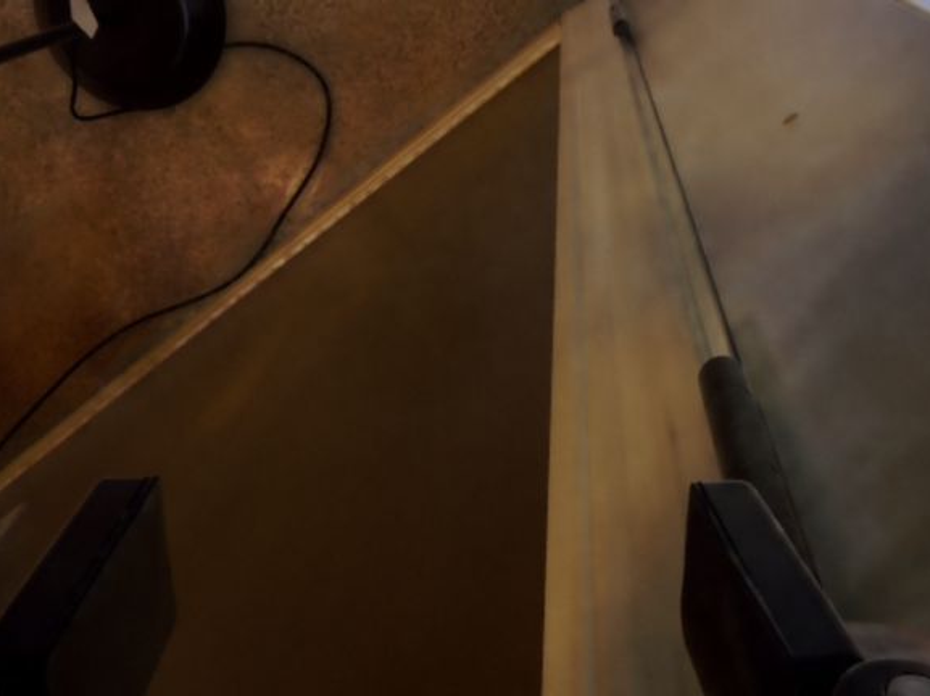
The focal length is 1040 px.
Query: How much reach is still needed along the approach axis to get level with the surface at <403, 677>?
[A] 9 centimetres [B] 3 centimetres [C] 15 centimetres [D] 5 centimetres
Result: C
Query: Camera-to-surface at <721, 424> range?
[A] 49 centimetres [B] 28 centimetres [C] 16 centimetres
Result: B
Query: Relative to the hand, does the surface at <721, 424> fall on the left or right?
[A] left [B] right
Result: B
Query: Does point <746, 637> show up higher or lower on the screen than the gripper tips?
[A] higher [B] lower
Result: B
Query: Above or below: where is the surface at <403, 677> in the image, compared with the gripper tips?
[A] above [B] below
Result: B
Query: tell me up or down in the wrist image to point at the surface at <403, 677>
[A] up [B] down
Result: B
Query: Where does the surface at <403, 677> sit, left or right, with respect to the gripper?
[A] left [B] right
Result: A
